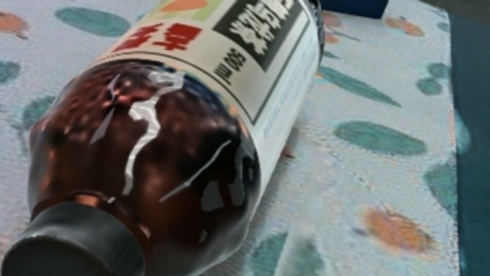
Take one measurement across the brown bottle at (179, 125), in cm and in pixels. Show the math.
Real size ~ 6.1 cm
Edges: (73, 79), (274, 166)
Apparent size = sqrt((274 - 73)**2 + (166 - 79)**2) = 219 px
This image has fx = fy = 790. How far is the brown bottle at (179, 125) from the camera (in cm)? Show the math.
Distance from the camera = focal length * real size / apparent size = 790 * 6.1 / 219 = 22.0 cm
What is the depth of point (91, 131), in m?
0.192
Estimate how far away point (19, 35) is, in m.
0.343
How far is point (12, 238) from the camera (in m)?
0.236
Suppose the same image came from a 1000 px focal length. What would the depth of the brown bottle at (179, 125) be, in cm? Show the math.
Distance from the camera = focal length * real size / apparent size = 1000 * 6.1 / 219 = 27.9 cm
